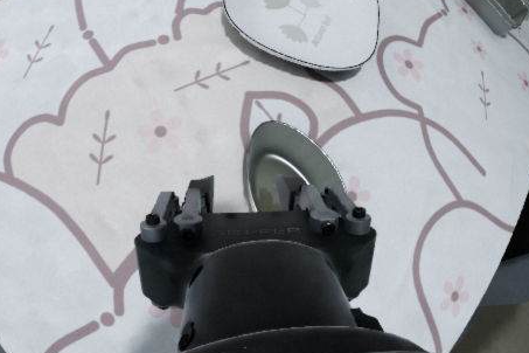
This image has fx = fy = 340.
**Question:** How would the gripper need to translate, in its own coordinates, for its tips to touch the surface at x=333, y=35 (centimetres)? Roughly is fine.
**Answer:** 12 to the right, 12 up, 17 forward

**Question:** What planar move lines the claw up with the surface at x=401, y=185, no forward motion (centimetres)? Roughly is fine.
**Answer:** 18 to the right, 4 down

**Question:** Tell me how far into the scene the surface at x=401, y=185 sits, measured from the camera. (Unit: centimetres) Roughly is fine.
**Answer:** 33

